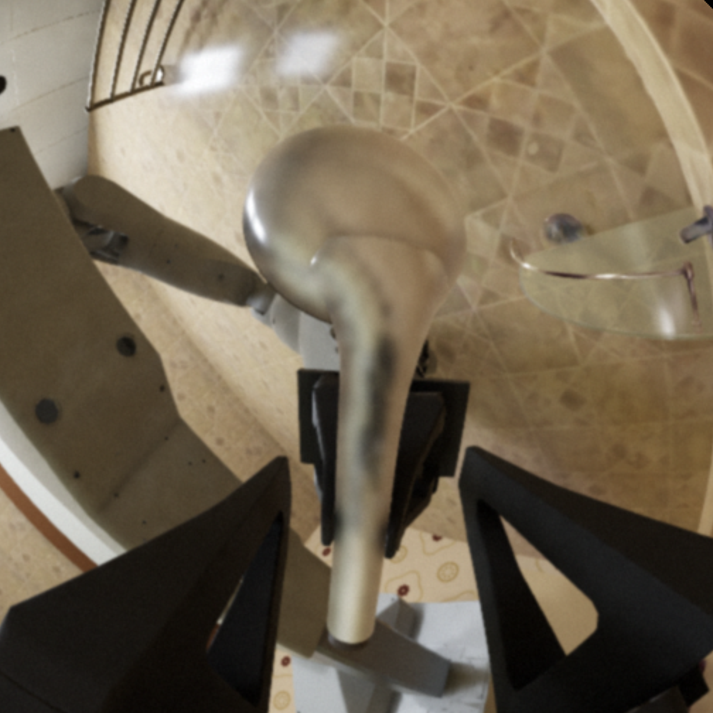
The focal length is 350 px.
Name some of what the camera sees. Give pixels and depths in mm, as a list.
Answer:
- glass corner shelf [642,283]: 235 mm

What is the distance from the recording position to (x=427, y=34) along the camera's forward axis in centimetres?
31.4

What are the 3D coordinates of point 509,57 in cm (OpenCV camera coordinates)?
(18.7, -35.9, 28.6)

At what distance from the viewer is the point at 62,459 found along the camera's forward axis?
0.238 meters

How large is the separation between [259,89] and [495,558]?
2.386ft

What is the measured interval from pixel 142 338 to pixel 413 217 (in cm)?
35.6

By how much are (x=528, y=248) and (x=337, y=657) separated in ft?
2.406

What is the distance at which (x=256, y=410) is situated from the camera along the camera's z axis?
5.628 feet

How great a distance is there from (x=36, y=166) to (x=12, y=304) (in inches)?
8.13

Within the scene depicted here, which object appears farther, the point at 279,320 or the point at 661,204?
the point at 279,320

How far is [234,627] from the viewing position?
0.189ft

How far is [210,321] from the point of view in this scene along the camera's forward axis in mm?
1335

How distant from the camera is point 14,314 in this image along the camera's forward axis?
0.227 m

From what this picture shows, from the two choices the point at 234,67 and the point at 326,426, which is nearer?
the point at 326,426

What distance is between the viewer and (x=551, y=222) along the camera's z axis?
397 millimetres

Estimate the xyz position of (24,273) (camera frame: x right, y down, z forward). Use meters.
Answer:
(-0.346, -0.090, 0.244)

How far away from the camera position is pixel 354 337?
10.7 cm

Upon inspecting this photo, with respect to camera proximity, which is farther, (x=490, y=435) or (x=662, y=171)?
(x=490, y=435)
